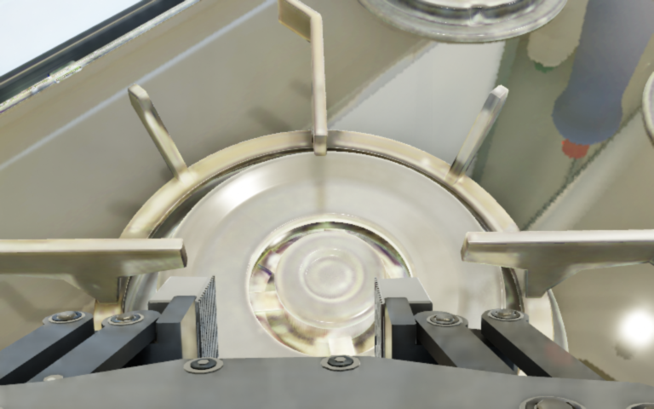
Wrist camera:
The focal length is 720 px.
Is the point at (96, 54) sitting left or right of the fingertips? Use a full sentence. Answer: Relative to my fingers, the point at (96, 54) is on my left.
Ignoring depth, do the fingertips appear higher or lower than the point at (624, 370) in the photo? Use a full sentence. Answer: The fingertips are higher in the photo.
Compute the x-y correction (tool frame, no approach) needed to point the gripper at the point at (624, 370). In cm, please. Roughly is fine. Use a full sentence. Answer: Before approaching the point at (624, 370), the arm must first move 13cm right and 7cm down.
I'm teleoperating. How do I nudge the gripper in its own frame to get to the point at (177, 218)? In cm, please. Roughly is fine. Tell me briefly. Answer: Move the gripper 6cm left, 2cm down and 20cm forward.
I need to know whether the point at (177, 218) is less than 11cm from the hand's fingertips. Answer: no
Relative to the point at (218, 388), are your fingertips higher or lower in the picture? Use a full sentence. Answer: The fingertips are higher in the picture.
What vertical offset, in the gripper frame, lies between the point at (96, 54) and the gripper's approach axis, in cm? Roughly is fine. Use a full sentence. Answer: In the gripper's frame, the point at (96, 54) sits relative to its pointing line, up or down, at 6cm up.
